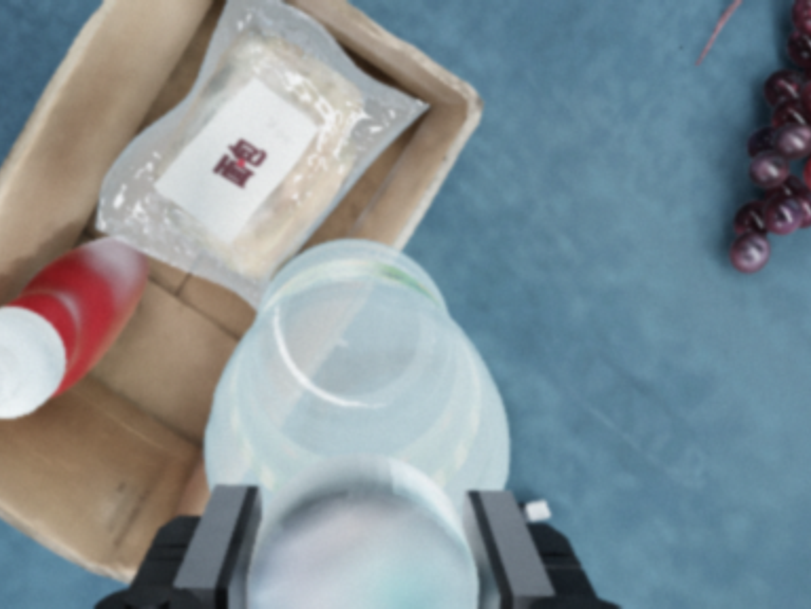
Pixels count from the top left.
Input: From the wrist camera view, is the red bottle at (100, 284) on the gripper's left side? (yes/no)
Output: Yes.
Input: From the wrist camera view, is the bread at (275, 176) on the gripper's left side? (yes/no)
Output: Yes.
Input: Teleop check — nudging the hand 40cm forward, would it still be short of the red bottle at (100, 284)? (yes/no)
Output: No.
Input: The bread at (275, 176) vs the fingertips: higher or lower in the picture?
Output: Higher.
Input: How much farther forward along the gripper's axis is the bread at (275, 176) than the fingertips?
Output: 13.6in.
